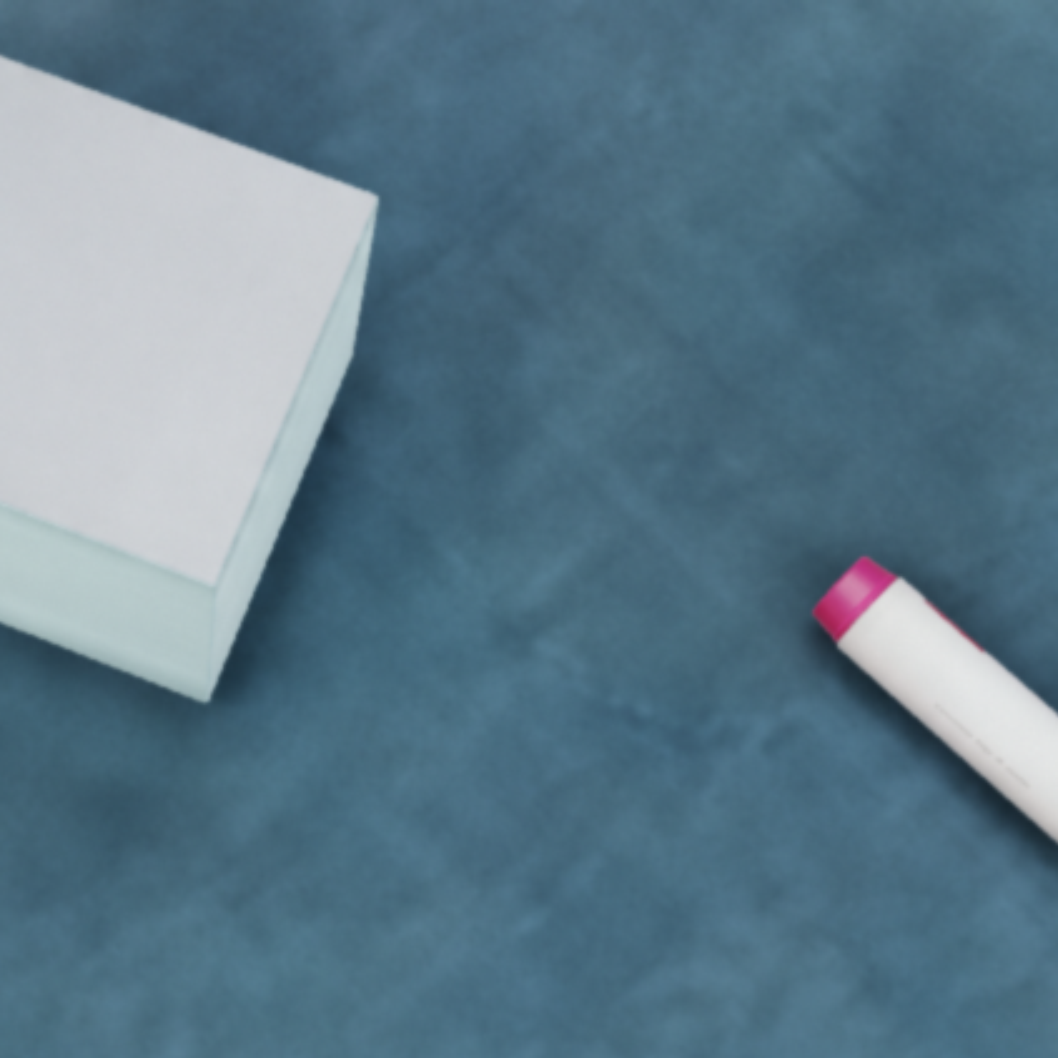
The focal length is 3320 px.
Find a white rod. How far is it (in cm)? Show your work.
Location: (908, 635)
Opposite edges: (933, 730), (995, 660)
Size in pixels = sqrt((995 - 933)**2 + (730 - 660)**2) = 94 px
Real size ~ 1.5 cm
Distance from the camera = focal length * real size / size in pixels = 3320 * 1.5 / 94 = 53.0 cm
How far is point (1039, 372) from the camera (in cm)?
58.5
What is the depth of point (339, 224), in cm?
52.0
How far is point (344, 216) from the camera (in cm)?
52.0
